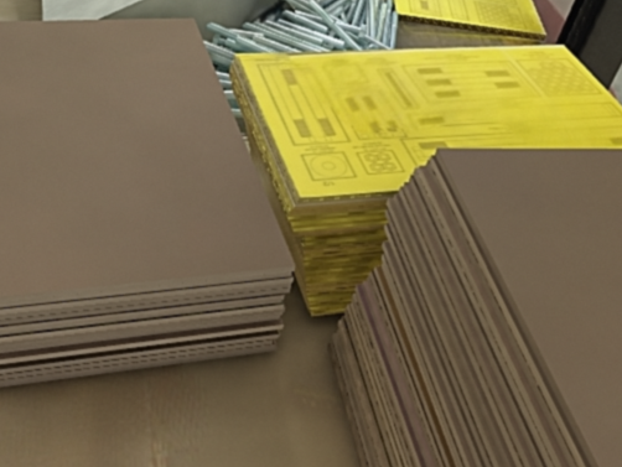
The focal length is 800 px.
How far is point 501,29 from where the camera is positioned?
1191 millimetres

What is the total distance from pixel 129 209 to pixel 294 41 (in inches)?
16.93

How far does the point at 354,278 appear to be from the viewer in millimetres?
721

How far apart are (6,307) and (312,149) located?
29.7 cm

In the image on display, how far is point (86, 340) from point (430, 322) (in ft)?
0.863

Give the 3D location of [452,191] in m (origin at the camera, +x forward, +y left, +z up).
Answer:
(0.581, -0.101, 0.029)

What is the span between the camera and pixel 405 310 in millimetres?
587

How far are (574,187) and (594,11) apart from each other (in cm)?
120.2

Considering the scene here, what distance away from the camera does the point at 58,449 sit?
583 mm

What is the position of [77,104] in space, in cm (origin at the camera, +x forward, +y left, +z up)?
(72.1, 21.4, 11.8)

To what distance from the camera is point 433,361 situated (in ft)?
1.796

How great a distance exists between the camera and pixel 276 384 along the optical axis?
665 millimetres

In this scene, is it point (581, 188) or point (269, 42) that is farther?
point (269, 42)

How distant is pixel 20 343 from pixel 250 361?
0.637 ft

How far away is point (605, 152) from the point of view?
640 mm

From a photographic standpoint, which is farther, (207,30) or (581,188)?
(207,30)

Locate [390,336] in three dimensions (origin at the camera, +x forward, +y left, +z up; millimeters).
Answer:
(598, -59, -77)

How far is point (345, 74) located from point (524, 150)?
244 millimetres

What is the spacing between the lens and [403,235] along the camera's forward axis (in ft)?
2.003

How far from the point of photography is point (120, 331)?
0.610 metres
